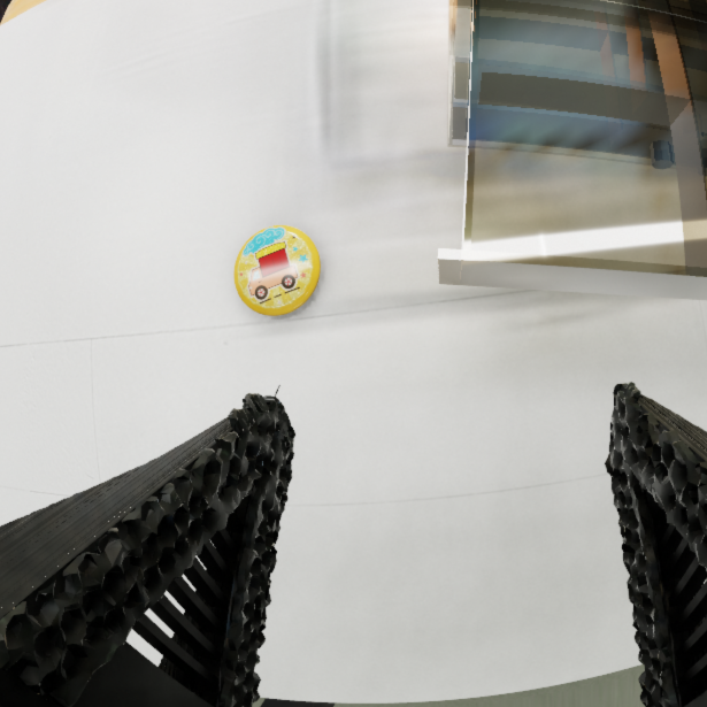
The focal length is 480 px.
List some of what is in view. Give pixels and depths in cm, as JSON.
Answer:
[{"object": "round yellow cartoon badge", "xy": [264, 273], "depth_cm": 21.6}, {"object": "translucent brown drawer box", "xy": [645, 39], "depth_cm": 13.0}]

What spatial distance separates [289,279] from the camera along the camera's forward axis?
214 mm

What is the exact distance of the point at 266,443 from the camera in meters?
0.092

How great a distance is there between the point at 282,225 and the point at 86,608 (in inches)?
7.73

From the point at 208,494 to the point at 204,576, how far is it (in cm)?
1.6

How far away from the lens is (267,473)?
9.3 centimetres

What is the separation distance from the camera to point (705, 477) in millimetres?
50

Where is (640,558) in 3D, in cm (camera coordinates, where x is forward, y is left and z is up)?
(7.0, -4.9, -3.9)

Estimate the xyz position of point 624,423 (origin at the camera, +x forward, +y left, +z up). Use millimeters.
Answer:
(79, -50, -14)

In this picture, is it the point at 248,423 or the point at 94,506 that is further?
the point at 248,423

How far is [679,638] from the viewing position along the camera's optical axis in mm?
59

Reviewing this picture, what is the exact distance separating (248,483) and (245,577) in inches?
0.69

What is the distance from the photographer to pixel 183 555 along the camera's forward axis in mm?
63

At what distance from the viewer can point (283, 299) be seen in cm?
21.4

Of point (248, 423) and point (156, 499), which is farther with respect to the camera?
point (248, 423)

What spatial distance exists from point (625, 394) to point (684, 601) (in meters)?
0.041

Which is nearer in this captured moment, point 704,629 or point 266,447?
point 704,629

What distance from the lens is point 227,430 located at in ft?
0.270
